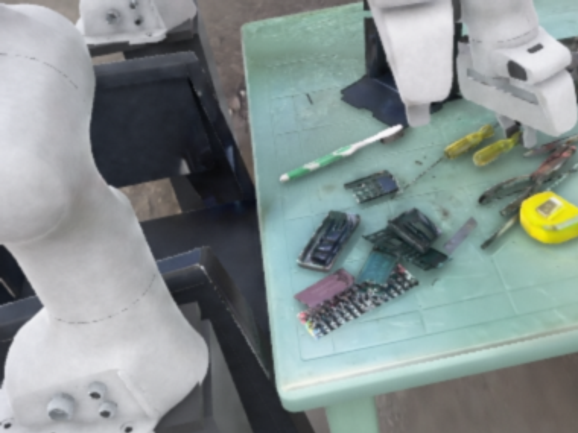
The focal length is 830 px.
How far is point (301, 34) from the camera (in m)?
1.44
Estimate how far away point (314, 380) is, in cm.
87.1
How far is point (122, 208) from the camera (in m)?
0.73
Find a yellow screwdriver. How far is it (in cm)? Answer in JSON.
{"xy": [479, 155], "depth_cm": 108.9}
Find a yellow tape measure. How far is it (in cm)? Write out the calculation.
Location: (546, 208)
Opposite edges: (523, 203), (577, 235)
Apparent span = √((577 − 523)² + (235 − 203)²) = 63 px
Real span ≈ 7.5 cm
Distance = focal length × real span / apparent span = 830 × 7.5 / 63 = 98.8 cm
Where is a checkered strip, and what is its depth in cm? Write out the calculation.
Location: (326, 319)
Opposite edges: (306, 328), (410, 274)
Apparent span = √((410 − 306)² + (328 − 274)²) = 117 px
Real span ≈ 13.8 cm
Distance = focal length × real span / apparent span = 830 × 13.8 / 117 = 97.9 cm
